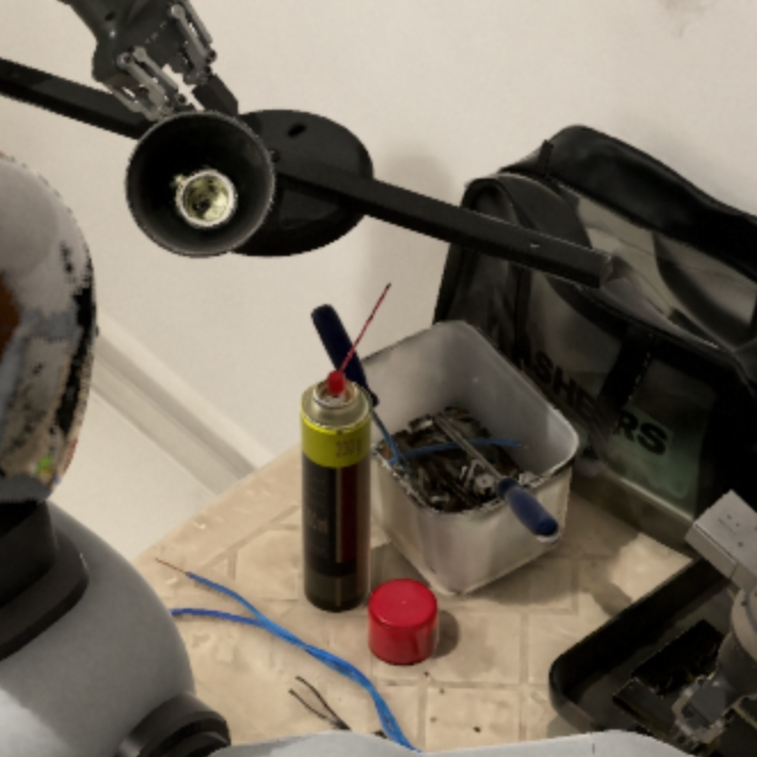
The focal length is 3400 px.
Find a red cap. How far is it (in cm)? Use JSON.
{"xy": [403, 607], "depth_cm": 262.8}
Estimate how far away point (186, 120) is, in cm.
227.5
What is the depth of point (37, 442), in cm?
176.9
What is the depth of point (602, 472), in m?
2.73
